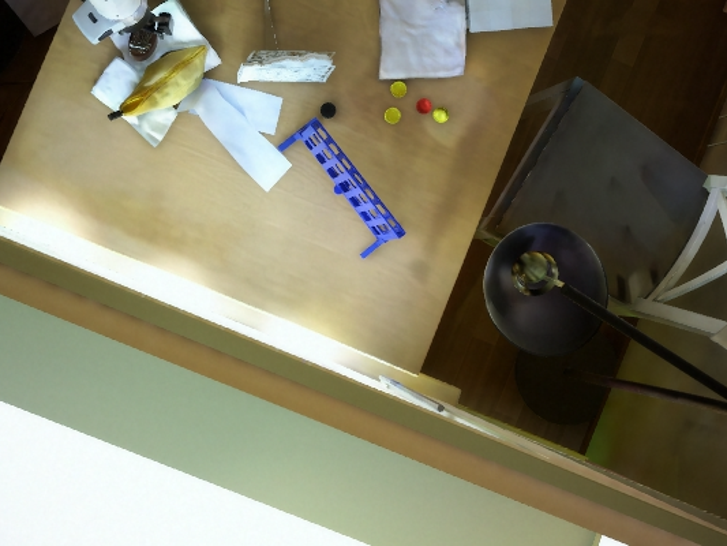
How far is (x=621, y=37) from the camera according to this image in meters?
3.423

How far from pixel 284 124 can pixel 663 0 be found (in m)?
1.380

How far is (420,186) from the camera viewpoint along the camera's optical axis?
2.585m

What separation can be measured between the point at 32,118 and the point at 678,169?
1.418 m

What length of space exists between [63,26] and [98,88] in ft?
0.457

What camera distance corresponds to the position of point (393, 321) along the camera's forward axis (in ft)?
8.456

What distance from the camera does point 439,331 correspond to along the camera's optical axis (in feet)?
10.988

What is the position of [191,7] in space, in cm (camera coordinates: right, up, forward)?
(-33.4, 51.6, 251.1)

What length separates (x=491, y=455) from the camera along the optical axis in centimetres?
114.8

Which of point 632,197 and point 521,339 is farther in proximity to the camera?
point 632,197

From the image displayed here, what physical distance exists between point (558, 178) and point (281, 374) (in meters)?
1.845

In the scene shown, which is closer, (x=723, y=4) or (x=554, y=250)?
(x=554, y=250)

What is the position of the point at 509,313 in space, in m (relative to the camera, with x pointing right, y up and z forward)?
(0.232, -0.064, 2.055)

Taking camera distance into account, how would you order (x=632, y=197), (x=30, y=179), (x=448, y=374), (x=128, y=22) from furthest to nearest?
1. (x=448, y=374)
2. (x=632, y=197)
3. (x=30, y=179)
4. (x=128, y=22)

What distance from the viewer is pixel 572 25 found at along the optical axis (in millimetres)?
3402

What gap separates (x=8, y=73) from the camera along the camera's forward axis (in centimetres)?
317.5

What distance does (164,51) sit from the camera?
8.204ft
